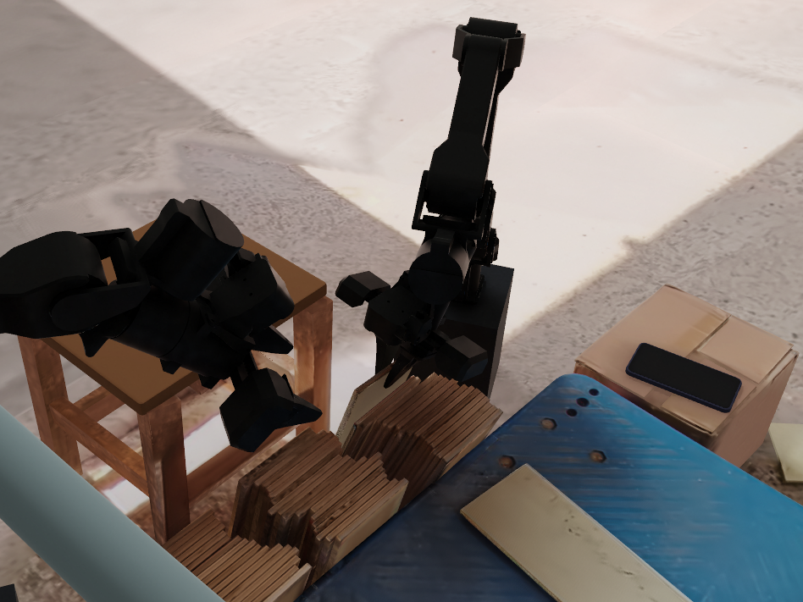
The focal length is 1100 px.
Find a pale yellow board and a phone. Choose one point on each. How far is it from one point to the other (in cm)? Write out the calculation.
Pale yellow board: at (799, 466), depth: about 156.9 cm
Phone: at (652, 360), depth: about 144.6 cm
Gap in the image plane: about 28.9 cm
Depth gap = 156.9 - 144.6 = 12.3 cm
Distance = sqrt(gap in the image plane^2 + depth gap^2) = sqrt(28.9^2 + 12.3^2) = 31.4 cm
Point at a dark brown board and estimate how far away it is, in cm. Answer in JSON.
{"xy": [238, 525], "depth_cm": 122.2}
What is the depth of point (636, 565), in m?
1.186
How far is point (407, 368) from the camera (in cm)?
127.0
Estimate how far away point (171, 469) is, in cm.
125.3
